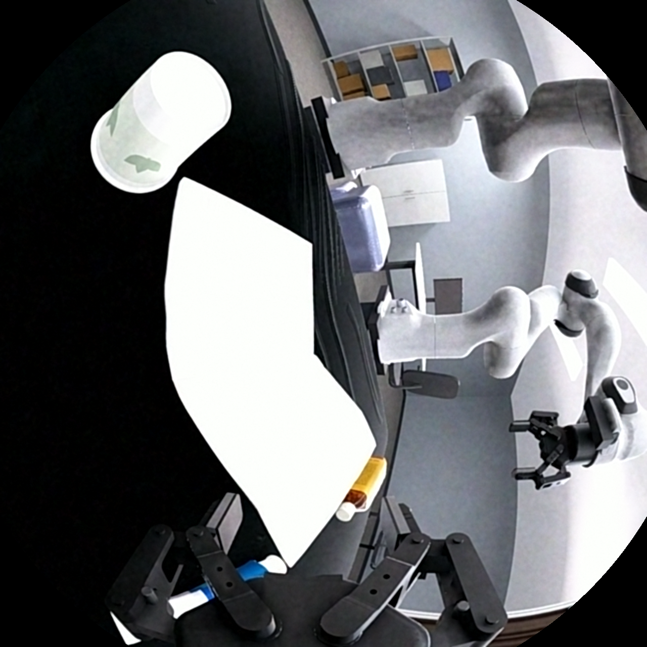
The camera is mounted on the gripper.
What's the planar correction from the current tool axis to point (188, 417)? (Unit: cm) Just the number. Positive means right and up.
-9.1, 4.4
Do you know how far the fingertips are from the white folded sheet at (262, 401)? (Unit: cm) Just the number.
9.6
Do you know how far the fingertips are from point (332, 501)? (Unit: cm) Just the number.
6.1
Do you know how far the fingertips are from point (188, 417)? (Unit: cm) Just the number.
10.5
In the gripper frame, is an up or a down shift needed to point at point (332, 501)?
down
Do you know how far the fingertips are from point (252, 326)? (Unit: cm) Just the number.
15.6
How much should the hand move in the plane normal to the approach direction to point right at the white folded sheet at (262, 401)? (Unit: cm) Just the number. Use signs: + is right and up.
-4.2, 5.1
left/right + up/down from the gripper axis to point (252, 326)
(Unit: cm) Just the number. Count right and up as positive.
-5.6, 11.3
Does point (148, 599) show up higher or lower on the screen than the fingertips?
lower
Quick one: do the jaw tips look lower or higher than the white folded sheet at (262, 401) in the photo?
lower
